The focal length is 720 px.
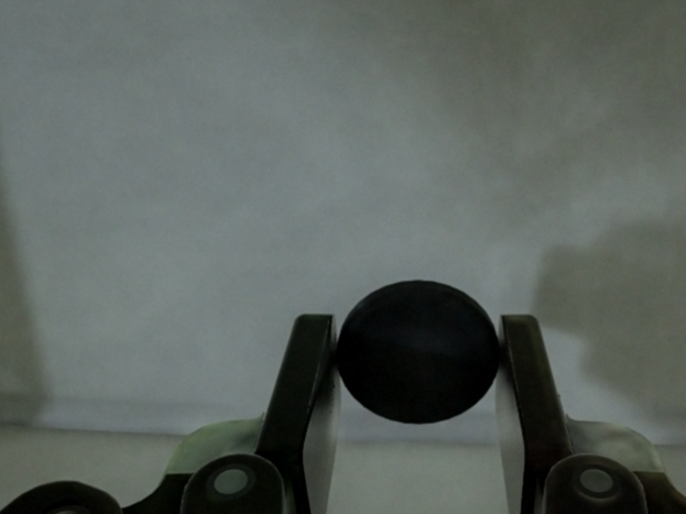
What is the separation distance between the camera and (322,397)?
108 mm

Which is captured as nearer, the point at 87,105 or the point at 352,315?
the point at 352,315

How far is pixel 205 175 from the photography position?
185 millimetres

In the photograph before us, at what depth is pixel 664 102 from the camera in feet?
0.547

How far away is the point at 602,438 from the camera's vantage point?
0.318ft

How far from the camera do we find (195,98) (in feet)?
0.589

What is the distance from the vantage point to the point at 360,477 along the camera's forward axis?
0.612 feet

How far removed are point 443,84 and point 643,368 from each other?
0.093m

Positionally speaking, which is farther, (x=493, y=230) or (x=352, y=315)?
(x=493, y=230)

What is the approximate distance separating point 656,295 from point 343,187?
87mm

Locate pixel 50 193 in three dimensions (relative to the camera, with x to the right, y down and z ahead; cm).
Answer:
(-7.3, -1.6, 19.1)

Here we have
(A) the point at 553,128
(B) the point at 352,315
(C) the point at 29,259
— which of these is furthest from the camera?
(C) the point at 29,259

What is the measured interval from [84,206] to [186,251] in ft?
0.090

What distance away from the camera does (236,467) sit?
0.090 m

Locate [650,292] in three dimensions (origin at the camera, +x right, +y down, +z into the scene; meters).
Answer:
(0.081, 0.009, 0.181)

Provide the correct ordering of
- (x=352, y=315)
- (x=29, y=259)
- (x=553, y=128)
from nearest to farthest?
(x=352, y=315)
(x=553, y=128)
(x=29, y=259)

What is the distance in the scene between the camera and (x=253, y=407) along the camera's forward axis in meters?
0.204

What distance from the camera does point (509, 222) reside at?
18.0 cm

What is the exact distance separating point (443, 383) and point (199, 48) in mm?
101

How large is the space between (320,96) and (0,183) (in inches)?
3.31

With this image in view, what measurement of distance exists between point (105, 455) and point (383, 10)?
135 mm

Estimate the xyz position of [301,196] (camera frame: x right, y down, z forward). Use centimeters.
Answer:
(-1.0, -1.5, 18.4)
